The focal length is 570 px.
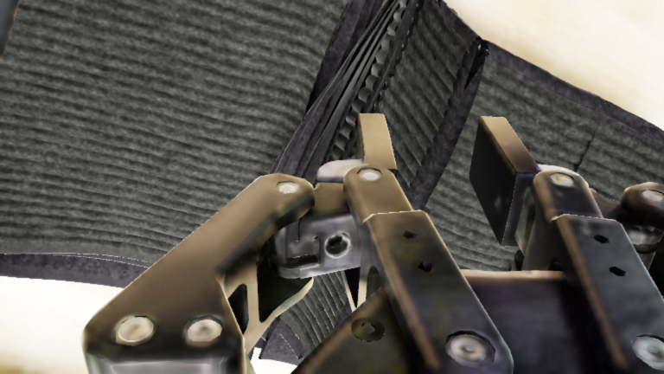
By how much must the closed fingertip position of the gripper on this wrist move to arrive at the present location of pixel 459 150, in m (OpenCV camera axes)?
(0.030, -0.005, 0.089)

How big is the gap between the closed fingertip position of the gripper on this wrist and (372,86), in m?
0.079

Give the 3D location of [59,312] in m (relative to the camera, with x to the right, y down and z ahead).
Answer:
(-0.174, 0.080, 0.361)

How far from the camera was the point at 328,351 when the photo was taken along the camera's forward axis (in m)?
0.082

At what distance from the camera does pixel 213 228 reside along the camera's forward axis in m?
0.106

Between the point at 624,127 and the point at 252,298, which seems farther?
the point at 624,127

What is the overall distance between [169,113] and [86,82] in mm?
39

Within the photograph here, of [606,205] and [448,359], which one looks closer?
[448,359]

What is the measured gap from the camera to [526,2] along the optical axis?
0.262 meters

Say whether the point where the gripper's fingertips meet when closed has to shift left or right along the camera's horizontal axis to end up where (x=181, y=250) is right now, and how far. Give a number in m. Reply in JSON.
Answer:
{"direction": "left", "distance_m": 0.055}

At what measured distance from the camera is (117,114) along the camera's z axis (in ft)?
0.897

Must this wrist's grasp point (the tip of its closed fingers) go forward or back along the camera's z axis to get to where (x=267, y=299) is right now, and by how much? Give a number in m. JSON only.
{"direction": "back", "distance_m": 0.049}

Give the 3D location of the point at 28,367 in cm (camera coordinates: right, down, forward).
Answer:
(-20.8, 12.4, 38.8)

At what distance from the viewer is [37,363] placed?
38.6cm

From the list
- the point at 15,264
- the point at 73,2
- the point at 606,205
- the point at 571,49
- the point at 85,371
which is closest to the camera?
the point at 606,205

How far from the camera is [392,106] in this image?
0.871ft

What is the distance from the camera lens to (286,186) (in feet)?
0.396

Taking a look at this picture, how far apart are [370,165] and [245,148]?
0.163m

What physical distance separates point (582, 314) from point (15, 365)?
406mm

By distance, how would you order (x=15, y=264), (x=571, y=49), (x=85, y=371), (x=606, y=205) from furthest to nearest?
(x=85, y=371) → (x=15, y=264) → (x=571, y=49) → (x=606, y=205)

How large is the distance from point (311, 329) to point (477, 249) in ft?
0.343

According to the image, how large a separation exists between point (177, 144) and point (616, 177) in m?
0.211

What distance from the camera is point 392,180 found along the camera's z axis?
124 millimetres

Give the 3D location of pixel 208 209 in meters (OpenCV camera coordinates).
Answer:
(-0.066, 0.012, 0.302)

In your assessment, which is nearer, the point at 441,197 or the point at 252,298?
the point at 252,298

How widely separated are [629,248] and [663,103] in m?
0.231

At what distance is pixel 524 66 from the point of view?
0.238m
